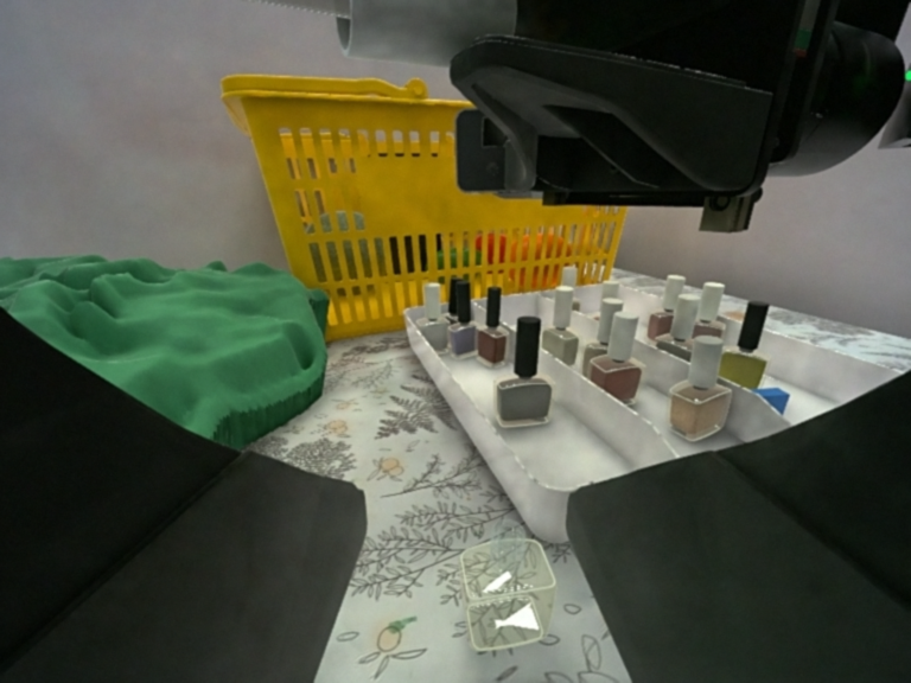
[request] Aligning with the small clear bottle at pixel x=509, y=595. Lateral correction? Vertical correction?
[reply] Right by 15 millimetres; down by 55 millimetres
[request] Aligning with the yellow shopping basket at pixel x=400, y=187. Lateral correction? Vertical correction?
[reply] Left by 56 millimetres; up by 98 millimetres
[request] Aligning with the surface at x=540, y=1. Lateral correction? Vertical correction?
[reply] Right by 16 millimetres; up by 104 millimetres
[request] Aligning with the surface at x=584, y=170. Lateral correction? Vertical correction?
[reply] Right by 45 millimetres; up by 79 millimetres
[request] What is the lateral distance, with direction, from the gripper tips to the dark red nail polish bottle at pixel x=489, y=345?
[reply] Right by 27 millimetres
[request] Report the depth value at the dark red nail polish bottle at pixel x=489, y=345.
[reply] 323 millimetres
[request] how far till the fingertips are even with the yellow shopping basket at pixel x=400, y=187
[reply] 310 millimetres
[request] Estimate the camera's range to the small clear bottle at pixel x=509, y=595.
[reply] 120 millimetres
